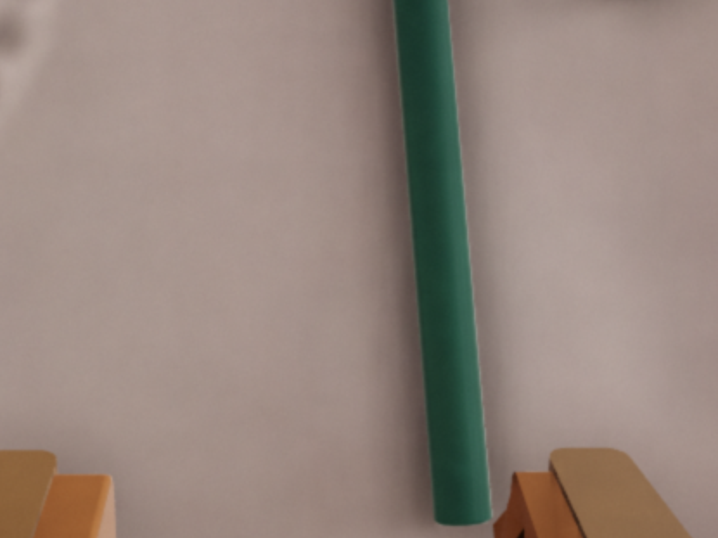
How much distance separates the camera from the green stick seen at (x=440, y=140)? (in inches) Return JSON.
Answer:
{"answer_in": 4}
i need the depth for the point at (x=40, y=511)
(in inches) Return JSON.
Answer:
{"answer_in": 2}
the depth at the point at (x=478, y=377)? (in inches) Return JSON.
Answer:
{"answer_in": 4}
camera to the point at (x=459, y=142) distance pls
(in inches) Return JSON.
Answer:
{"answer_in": 4}
farther from camera: the point at (x=25, y=505) than the point at (x=398, y=4)? Return JSON.
Answer:
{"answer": false}
